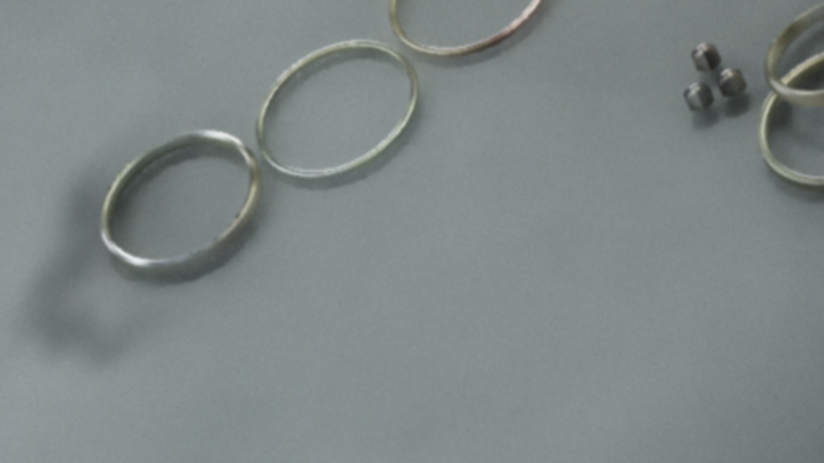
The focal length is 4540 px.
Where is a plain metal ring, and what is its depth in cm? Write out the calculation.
Location: (229, 232)
Edge pixels: (120, 262), (241, 142)
Size in the image = sqrt((241 - 120)^2 + (262 - 142)^2) = 170 px
Actual size ≈ 2.0 cm
Depth = focal length * actual size / size in the image = 4540 * 2.0 / 170 = 53.4 cm
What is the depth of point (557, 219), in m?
0.494
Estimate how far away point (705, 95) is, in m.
0.492
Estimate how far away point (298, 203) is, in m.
0.512
